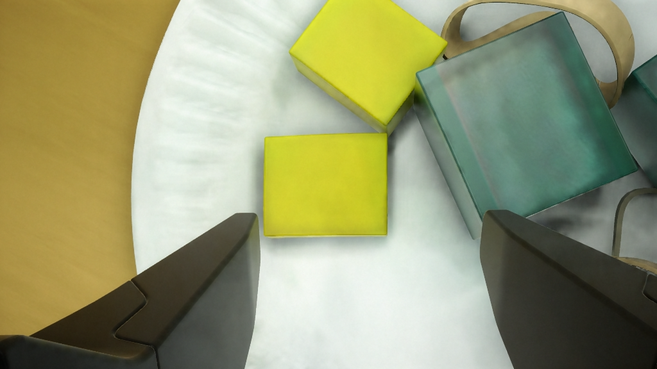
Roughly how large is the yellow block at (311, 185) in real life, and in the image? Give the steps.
Actual span: about 3.3 cm
Edge pixels: (263, 186), (387, 184)
Span in pixels = sqrt((387 - 263)^2 + (186 - 184)^2) = 124 px
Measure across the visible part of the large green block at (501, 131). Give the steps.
Actual span: about 4.2 cm
Edge pixels: (436, 160), (600, 90)
Span in pixels = sqrt((600 - 436)^2 + (160 - 90)^2) = 178 px
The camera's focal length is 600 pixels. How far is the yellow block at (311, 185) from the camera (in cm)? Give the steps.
Depth = focal length * actual span / span in pixels = 600 * 3.3 / 124 = 16.0 cm
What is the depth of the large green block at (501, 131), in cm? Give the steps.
Depth = focal length * actual span / span in pixels = 600 * 4.2 / 178 = 14.2 cm
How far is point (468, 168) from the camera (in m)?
0.134
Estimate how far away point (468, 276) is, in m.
0.160
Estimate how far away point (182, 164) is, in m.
0.161
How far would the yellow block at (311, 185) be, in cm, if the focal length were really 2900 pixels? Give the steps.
Depth = focal length * actual span / span in pixels = 2900 * 3.3 / 124 = 77.2 cm
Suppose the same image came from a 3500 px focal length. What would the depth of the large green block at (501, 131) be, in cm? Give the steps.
Depth = focal length * actual span / span in pixels = 3500 * 4.2 / 178 = 82.6 cm
